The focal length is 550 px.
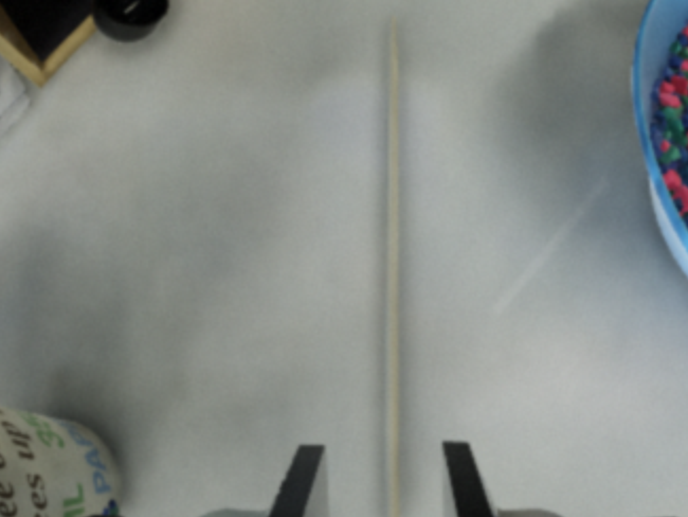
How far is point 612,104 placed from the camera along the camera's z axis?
0.21 metres

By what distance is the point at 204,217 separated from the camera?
234mm

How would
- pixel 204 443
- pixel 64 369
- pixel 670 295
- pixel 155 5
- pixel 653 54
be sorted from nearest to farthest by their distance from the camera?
1. pixel 653 54
2. pixel 670 295
3. pixel 204 443
4. pixel 64 369
5. pixel 155 5

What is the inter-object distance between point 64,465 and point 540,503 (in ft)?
0.57

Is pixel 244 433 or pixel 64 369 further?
pixel 64 369

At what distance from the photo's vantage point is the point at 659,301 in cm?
18.7

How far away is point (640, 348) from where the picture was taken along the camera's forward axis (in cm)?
18.5

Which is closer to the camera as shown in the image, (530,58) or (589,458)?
(589,458)

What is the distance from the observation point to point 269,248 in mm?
224

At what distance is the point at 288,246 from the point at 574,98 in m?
0.14

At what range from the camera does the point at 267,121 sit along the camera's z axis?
0.24 meters

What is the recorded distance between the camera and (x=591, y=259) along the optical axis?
0.646 feet

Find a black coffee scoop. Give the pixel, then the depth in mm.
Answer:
[147,5], 267 mm

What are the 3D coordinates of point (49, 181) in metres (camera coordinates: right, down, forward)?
(-0.154, -0.036, 0.258)

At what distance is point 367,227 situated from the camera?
21.8 centimetres

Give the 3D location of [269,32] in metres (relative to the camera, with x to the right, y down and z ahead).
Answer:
(-0.038, -0.109, 0.252)

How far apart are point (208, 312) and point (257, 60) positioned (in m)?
0.12

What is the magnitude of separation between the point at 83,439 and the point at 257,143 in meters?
0.15
